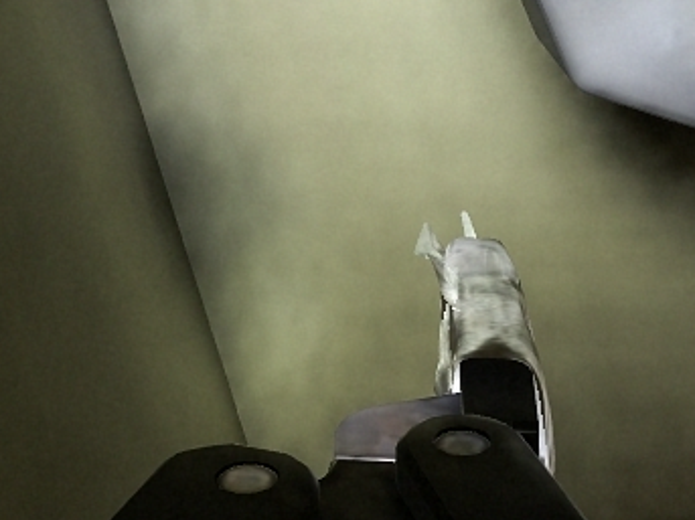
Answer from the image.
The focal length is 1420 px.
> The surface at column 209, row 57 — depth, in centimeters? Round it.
29 centimeters
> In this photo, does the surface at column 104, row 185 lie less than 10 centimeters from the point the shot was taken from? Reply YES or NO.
NO
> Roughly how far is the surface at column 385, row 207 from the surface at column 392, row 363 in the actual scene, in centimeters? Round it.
3 centimeters
